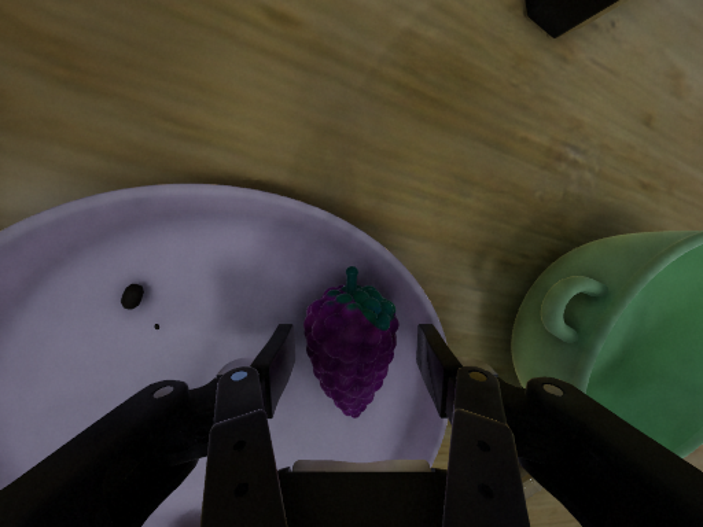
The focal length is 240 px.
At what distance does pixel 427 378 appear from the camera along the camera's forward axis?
0.10 meters

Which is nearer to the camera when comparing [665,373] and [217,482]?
[217,482]

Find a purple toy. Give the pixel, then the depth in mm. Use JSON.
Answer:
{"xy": [346, 345], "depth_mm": 98}

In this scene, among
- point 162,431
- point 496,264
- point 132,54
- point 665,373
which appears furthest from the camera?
point 665,373

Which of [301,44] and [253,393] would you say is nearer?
[253,393]

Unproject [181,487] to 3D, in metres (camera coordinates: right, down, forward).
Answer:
(-0.100, 0.132, 0.140)

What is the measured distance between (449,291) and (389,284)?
4.6 centimetres

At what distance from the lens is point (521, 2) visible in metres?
0.13

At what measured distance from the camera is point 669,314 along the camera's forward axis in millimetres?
184

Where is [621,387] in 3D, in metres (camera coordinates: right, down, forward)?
(0.219, 0.101, 0.193)

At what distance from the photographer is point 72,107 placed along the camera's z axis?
97 millimetres

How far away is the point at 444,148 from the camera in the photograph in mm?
134

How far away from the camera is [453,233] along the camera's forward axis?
0.481 ft

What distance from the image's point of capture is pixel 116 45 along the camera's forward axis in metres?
0.10

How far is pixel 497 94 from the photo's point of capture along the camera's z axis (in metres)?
0.13

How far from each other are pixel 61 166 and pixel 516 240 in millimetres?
240

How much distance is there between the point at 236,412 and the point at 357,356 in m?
0.05

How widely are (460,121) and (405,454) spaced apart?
215 mm
